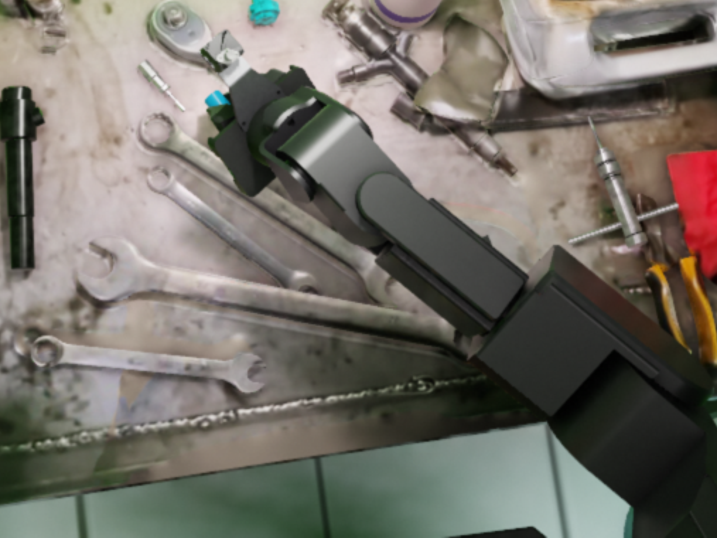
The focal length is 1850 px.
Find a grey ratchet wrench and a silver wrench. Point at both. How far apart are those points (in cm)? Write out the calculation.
Grey ratchet wrench: at (176, 34), depth ~ 166.1 cm
Silver wrench: at (267, 200), depth ~ 164.2 cm
Difference in the image plane ~ 17.0 cm
Depth difference = 166.1 - 164.2 = 1.9 cm
Straight-line distance = sqrt(difference in the image plane**2 + depth difference**2) = sqrt(17.0**2 + 1.9**2) = 17.1 cm
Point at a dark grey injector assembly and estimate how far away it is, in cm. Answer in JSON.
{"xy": [358, 23], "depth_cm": 166.6}
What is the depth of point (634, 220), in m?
1.656
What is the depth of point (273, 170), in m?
1.485
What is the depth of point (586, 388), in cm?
145.0
